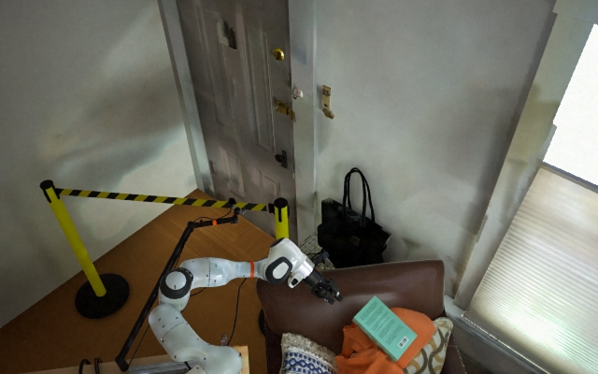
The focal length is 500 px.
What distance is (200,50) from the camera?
281.5 cm

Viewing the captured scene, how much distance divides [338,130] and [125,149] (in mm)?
1496

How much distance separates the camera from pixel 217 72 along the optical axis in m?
2.824

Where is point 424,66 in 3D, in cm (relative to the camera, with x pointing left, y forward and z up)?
(-47.1, 185.9, 45.0)

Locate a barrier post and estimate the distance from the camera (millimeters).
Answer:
[107, 294], 3152 millimeters

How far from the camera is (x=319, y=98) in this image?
92.92 inches

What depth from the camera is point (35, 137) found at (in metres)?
2.631

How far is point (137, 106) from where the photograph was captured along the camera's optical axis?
306.5 centimetres

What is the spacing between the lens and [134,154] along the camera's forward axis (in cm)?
322.3

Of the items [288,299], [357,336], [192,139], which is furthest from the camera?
[192,139]

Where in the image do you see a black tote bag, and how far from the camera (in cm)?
[382,236], 251.9 cm

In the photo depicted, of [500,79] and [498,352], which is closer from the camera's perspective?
[500,79]

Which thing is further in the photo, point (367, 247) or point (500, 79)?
point (367, 247)

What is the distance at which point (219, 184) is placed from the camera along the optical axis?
363.1 centimetres

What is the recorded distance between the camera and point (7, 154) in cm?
255.7

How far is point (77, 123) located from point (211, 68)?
816 mm

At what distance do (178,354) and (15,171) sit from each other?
63.95 inches

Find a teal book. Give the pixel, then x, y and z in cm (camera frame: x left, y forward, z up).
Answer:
(382, 318), at (-35.0, 207.3, -54.9)

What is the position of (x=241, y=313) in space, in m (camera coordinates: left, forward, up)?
(0.358, 3.091, -0.789)

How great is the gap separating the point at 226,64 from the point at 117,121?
801mm
